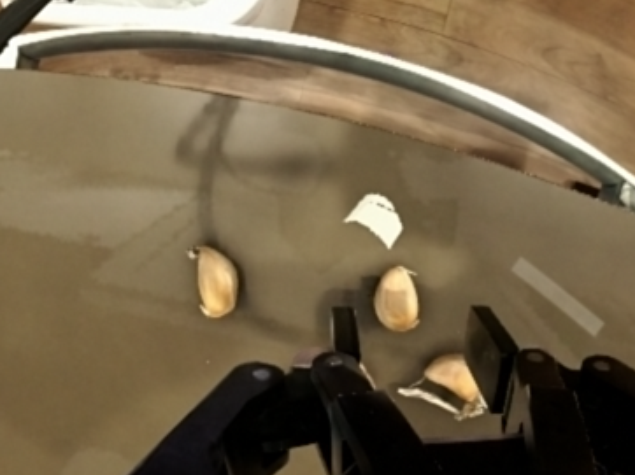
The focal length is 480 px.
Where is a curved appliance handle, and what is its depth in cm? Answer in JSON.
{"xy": [479, 102], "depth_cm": 28.5}
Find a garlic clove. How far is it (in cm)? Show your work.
Position in the image: (397, 300)
Edge pixels: (387, 272), (400, 331)
Apparent size = sqrt((400 - 387)^2 + (331 - 272)^2) = 60 px
Actual size: about 2.8 cm
Distance = focal length * actual size / apparent size = 480 * 2.8 / 60 = 22.4 cm
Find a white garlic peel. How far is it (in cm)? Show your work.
Position in the image: (392, 228)
Edge pixels: (357, 206), (400, 231)
Apparent size = sqrt((400 - 357)^2 + (231 - 206)^2) = 50 px
Actual size: about 2.3 cm
Distance = focal length * actual size / apparent size = 480 * 2.3 / 50 = 22.1 cm
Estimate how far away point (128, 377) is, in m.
0.238
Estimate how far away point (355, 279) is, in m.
0.220
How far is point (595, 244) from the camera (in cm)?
21.6
